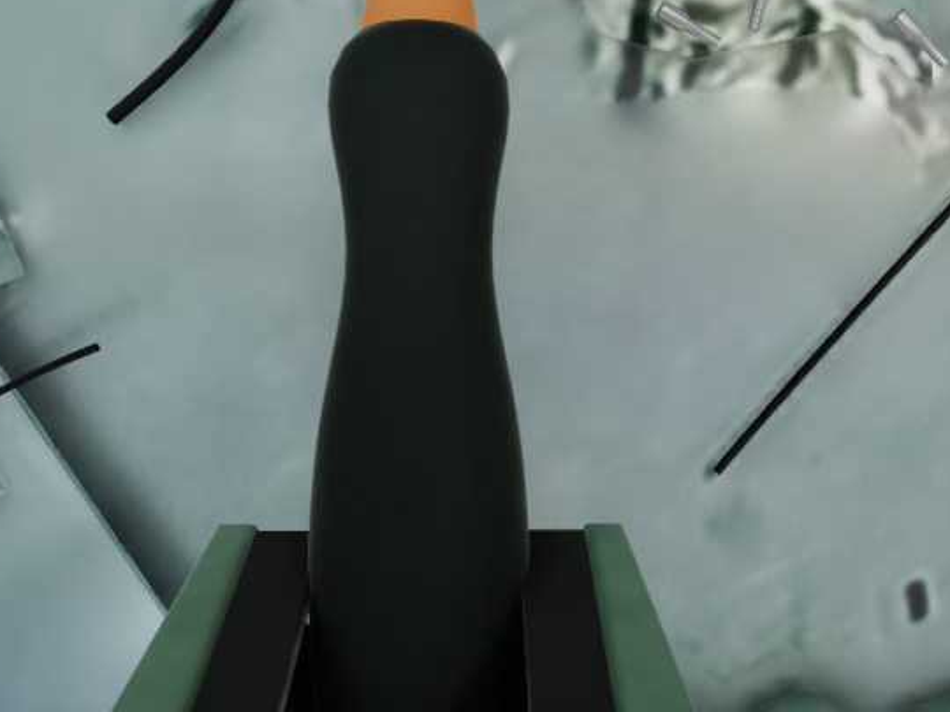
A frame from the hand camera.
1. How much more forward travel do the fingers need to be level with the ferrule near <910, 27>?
8.1 centimeters.
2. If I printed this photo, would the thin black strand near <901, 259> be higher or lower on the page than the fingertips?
Higher.
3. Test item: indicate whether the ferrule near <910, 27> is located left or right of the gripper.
Right.
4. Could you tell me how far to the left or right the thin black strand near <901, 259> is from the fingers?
Right: 8.5 centimeters.
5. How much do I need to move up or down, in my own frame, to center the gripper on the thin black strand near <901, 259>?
Up: 1.8 centimeters.
